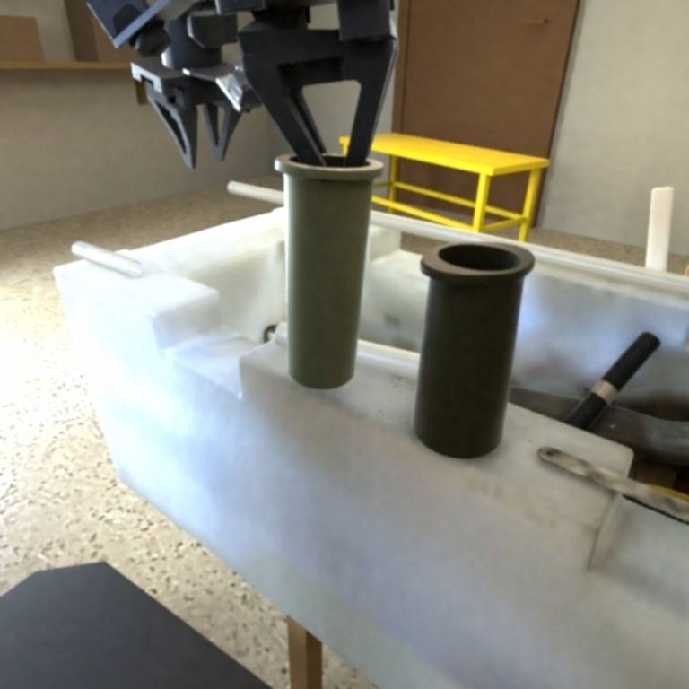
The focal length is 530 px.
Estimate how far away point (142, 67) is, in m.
0.498
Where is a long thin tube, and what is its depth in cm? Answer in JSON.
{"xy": [413, 225], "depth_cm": 60.9}
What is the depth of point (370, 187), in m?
0.252
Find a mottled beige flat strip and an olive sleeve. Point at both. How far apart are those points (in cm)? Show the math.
Mottled beige flat strip: at (666, 502), depth ≈ 24.1 cm
Olive sleeve: at (312, 205), depth ≈ 24.5 cm
Gap across the image ≈ 21.2 cm
Depth gap = 24.5 - 24.1 = 0.4 cm
Total distance = sqrt(gap across the image^2 + depth gap^2) = sqrt(21.2^2 + 0.4^2) = 21.2 cm
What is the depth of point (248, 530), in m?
0.458
